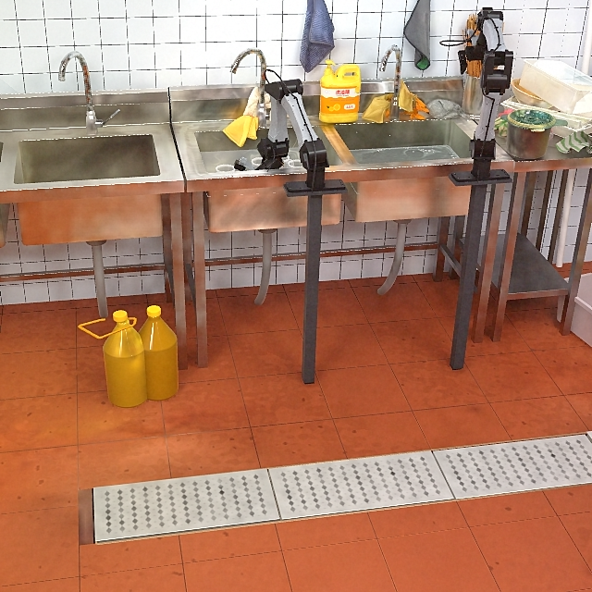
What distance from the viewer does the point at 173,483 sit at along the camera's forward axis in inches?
125.66

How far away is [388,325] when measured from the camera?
4.072m

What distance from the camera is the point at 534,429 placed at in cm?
350.0

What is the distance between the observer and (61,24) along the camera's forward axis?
3563mm

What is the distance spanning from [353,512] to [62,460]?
3.306 ft

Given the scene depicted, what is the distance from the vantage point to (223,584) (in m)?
2.832

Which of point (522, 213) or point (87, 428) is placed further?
point (522, 213)

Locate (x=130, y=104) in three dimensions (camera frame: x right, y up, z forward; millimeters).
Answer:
(-642, 742, 3735)

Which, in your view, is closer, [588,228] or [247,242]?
[588,228]

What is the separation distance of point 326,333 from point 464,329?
599mm

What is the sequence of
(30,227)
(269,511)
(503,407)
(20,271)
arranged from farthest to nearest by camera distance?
1. (20,271)
2. (503,407)
3. (30,227)
4. (269,511)

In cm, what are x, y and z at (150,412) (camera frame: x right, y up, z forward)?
(-53.3, -42.5, 351.5)

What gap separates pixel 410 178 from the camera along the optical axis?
3503 millimetres

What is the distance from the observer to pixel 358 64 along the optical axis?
3874 mm

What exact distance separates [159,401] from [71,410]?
319 millimetres

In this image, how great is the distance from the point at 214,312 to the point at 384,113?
3.603 ft

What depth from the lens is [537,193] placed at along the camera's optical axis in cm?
436.3
